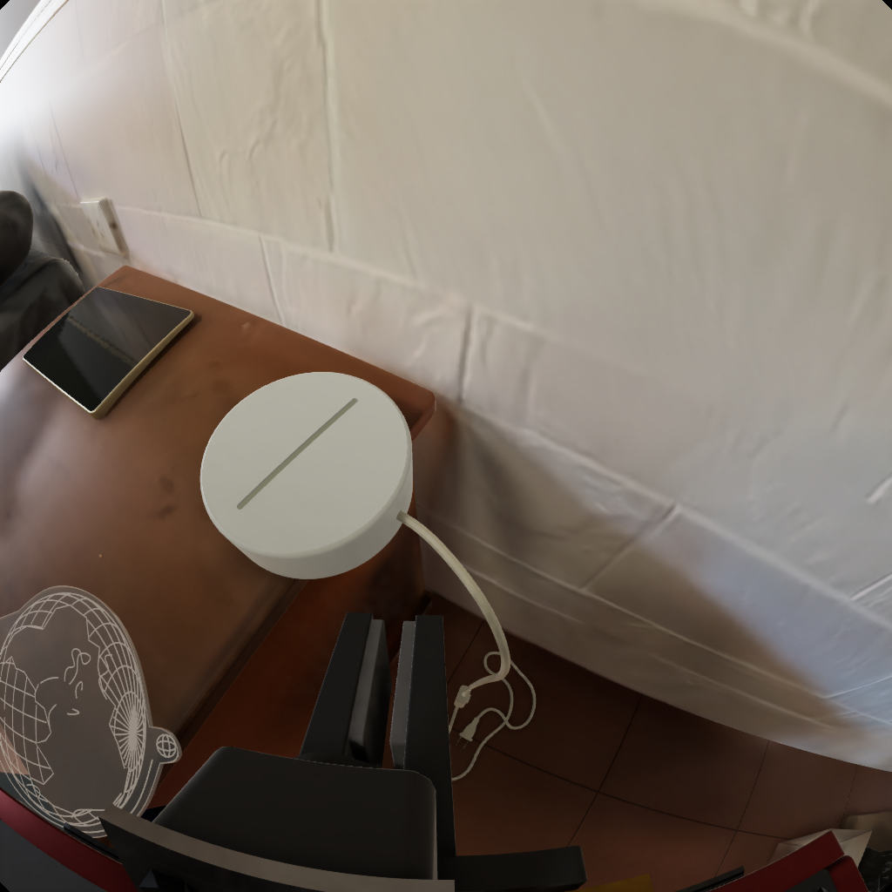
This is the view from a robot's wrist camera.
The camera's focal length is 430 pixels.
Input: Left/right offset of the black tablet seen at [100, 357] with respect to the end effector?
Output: Left: 27.3 centimeters.
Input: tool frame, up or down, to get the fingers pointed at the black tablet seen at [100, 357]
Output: Up.
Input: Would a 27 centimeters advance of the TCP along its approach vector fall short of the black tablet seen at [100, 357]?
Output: Nope.
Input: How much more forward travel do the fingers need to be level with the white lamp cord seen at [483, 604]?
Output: About 6.4 centimeters.
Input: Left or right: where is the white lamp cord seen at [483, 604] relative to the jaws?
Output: Right.
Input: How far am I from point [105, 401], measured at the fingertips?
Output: About 28.5 centimeters.
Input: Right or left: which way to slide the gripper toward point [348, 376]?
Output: Left.
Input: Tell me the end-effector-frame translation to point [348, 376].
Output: Left: 3.7 centimeters, up: 4.9 centimeters, forward: 13.6 centimeters.
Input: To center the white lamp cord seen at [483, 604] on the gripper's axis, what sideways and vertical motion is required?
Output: Right: 2.9 centimeters, down: 3.7 centimeters.
